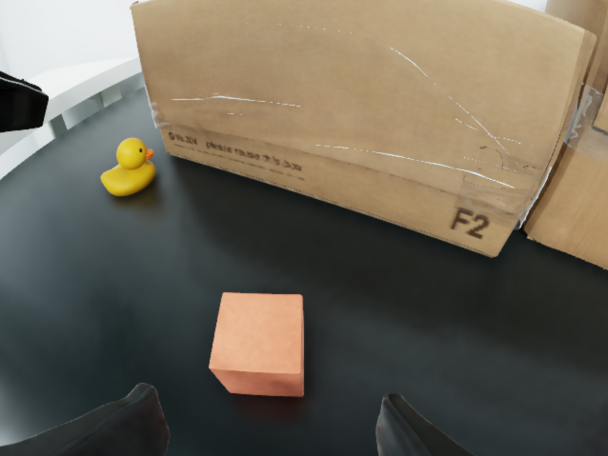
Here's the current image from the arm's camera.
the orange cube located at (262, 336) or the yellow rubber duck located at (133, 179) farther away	The yellow rubber duck
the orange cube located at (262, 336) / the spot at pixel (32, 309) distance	178 mm
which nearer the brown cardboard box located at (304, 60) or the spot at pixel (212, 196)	The brown cardboard box located at (304, 60)
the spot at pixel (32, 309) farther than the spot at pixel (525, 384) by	33 mm
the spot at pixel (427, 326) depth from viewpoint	150 mm
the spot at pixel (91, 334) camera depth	144 mm
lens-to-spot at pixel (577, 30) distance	73 mm
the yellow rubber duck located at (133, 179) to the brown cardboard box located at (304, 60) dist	173 mm
